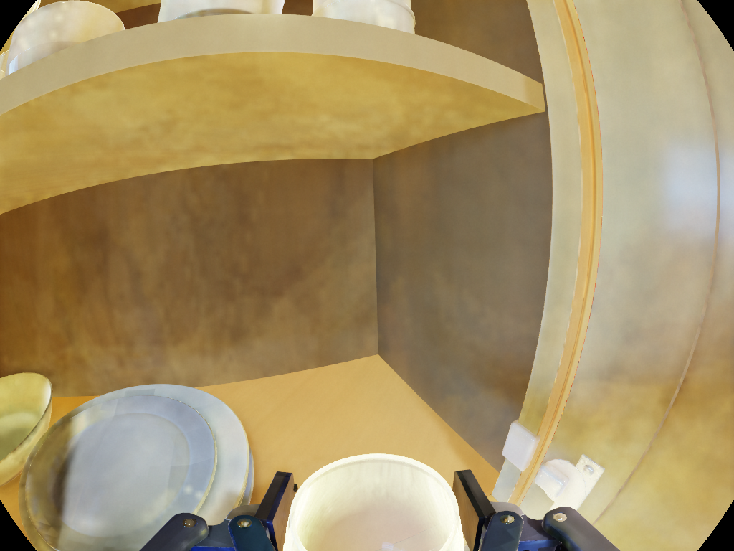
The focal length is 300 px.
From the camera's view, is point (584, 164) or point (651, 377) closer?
point (651, 377)

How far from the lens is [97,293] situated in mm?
271

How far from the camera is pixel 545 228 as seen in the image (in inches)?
6.35

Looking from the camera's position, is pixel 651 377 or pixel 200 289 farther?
pixel 200 289

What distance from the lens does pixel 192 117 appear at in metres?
0.135

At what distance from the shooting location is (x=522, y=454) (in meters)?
0.156

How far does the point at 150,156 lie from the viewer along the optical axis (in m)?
0.199

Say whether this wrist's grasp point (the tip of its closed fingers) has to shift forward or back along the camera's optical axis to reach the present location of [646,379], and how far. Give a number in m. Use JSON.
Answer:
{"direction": "back", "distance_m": 0.035}

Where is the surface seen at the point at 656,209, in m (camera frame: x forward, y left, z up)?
(0.077, -0.118, 0.027)

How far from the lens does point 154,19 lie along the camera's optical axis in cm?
21.4

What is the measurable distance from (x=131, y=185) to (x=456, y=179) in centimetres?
36.4

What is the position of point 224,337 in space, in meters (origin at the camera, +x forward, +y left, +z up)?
(0.354, 0.188, -0.082)

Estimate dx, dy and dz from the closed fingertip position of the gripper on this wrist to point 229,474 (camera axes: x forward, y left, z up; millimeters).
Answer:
(64, 114, -60)

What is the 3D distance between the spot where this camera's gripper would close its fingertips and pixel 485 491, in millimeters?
150

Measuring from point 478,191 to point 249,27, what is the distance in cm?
19.0

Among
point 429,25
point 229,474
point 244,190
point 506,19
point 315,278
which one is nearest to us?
point 506,19

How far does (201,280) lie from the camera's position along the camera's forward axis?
12.94 inches

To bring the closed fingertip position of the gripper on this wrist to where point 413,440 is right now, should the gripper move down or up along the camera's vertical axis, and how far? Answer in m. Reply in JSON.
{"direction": "down", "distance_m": 0.068}

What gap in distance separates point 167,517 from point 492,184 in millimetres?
345

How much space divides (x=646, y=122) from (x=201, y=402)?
41.3 centimetres

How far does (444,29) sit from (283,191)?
25.8 centimetres

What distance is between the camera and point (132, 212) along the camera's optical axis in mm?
276

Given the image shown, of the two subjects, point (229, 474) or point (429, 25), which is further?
point (429, 25)

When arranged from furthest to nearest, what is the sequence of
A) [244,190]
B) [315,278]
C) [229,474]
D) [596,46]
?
[315,278], [244,190], [229,474], [596,46]

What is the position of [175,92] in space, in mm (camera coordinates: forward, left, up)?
(97, 87, 83)

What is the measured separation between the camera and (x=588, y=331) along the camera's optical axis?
117 millimetres

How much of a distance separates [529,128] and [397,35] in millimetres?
109
